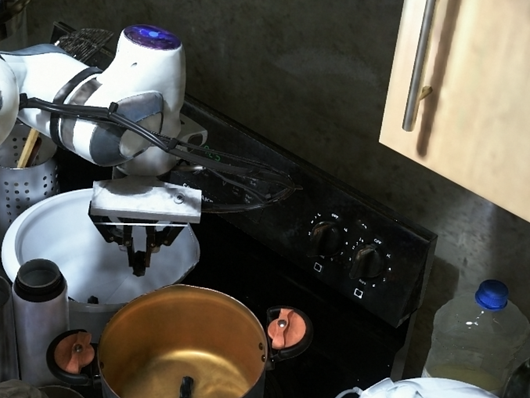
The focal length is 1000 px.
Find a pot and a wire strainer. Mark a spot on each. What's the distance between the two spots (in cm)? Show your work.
Pot: pixel (136, 356), depth ≈ 146.4 cm
Wire strainer: pixel (59, 42), depth ≈ 153.3 cm
Gap in the image plane ≈ 48.7 cm
Depth gap = 153.3 - 146.4 = 6.9 cm
Total distance = sqrt(gap in the image plane^2 + depth gap^2) = sqrt(48.7^2 + 6.9^2) = 49.2 cm
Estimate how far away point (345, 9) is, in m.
1.360
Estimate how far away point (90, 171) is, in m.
1.775
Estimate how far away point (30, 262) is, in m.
1.331
